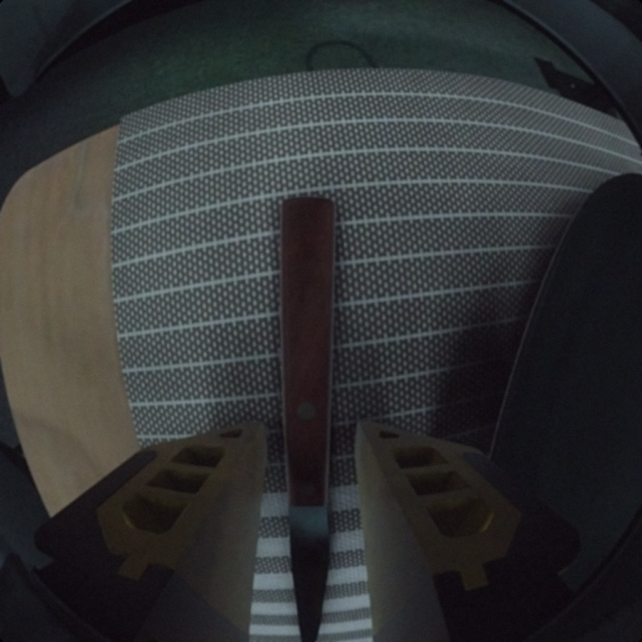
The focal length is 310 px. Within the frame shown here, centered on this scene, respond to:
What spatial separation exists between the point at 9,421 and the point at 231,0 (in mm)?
1730

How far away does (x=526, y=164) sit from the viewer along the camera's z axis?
94 mm

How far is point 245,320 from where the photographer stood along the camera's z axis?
0.314ft

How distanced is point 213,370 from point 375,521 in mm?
66

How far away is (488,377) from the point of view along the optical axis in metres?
0.098

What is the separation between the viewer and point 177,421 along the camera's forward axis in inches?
3.81

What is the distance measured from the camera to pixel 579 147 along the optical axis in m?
0.094

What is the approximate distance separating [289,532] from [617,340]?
15.0 centimetres

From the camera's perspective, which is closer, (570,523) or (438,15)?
(570,523)

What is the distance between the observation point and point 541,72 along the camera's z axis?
2.198 ft

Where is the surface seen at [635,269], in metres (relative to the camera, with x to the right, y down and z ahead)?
(0.137, -0.023, 0.085)

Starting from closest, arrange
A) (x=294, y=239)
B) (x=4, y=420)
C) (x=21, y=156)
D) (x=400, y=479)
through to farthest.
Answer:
(x=400, y=479) → (x=294, y=239) → (x=21, y=156) → (x=4, y=420)

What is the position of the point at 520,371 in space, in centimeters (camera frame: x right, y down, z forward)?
(5.4, 1.4, 7.1)

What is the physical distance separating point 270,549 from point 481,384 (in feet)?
0.337

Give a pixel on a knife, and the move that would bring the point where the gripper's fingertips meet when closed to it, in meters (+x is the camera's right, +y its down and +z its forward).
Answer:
(313,403), offset (0.001, -0.012, -0.005)

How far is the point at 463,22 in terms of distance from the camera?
0.659 metres

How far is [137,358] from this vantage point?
9.6 centimetres

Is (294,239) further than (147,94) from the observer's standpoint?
No
